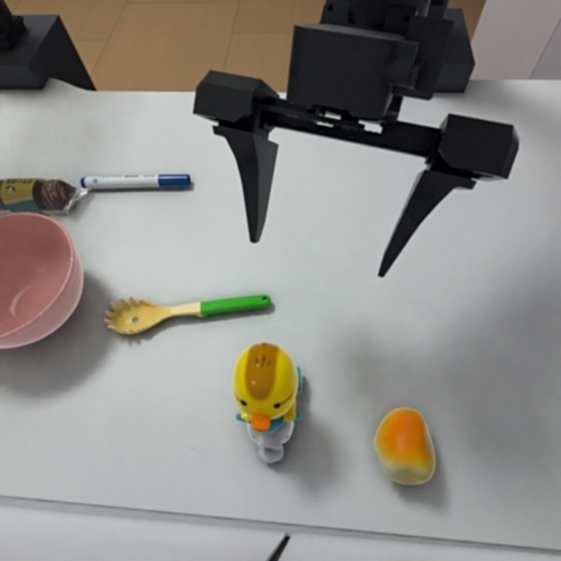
The surface at (261, 451) is farther from the camera than the yellow duck toy located at (272, 405) by two inches.
Looking at the pasta fork located at (134, 310) and the surface at (280, 165), the camera sits closer to the pasta fork located at (134, 310).
Measured from the camera, the surface at (177, 560) is six inches away.
The z-distance from the camera to the surface at (275, 445) is thirteen inches.
The depth of the surface at (442, 500) is fourteen inches.
From where the picture was taken, the surface at (220, 100) is about ten inches away.
